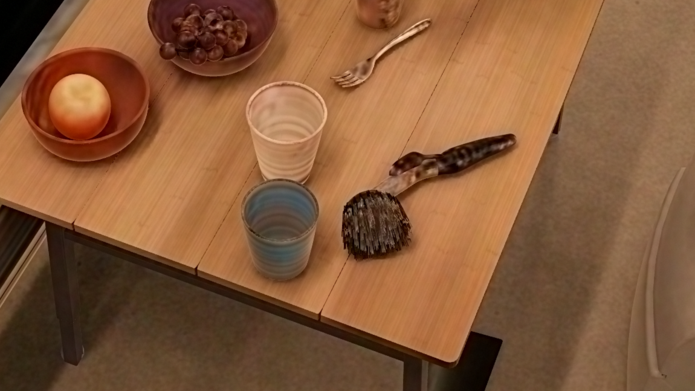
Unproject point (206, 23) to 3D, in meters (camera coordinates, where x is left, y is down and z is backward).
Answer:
(0.166, -0.204, -1.635)

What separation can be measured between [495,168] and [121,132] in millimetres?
431

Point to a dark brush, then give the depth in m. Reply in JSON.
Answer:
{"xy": [365, 213], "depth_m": 1.482}

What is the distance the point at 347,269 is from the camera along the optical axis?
151.2 cm

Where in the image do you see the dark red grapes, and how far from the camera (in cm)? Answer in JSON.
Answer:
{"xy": [208, 31], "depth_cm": 159.1}

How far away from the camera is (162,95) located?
165.1cm

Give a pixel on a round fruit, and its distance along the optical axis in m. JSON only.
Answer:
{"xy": [86, 96], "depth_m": 1.552}

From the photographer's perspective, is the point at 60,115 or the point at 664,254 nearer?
the point at 60,115

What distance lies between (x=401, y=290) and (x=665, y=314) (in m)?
0.461

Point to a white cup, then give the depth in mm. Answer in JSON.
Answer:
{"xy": [278, 107], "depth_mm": 1555}

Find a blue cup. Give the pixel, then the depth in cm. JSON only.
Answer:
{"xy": [271, 237], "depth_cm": 152.8}

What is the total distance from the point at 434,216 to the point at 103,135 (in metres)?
0.394

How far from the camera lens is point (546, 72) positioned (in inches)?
66.94

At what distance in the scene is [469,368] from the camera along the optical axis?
1960mm

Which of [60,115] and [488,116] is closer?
[60,115]

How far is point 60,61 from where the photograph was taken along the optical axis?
160.5cm

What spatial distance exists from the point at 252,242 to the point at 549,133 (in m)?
0.411

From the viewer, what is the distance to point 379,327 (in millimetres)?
1470

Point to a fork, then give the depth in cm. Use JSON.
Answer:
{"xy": [358, 71], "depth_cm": 168.3}

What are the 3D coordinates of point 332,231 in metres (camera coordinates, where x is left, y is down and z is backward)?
(0.017, 0.040, -1.542)

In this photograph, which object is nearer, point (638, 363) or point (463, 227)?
point (463, 227)

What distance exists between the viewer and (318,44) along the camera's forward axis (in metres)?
1.712

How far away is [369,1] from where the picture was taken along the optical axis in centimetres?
168.4
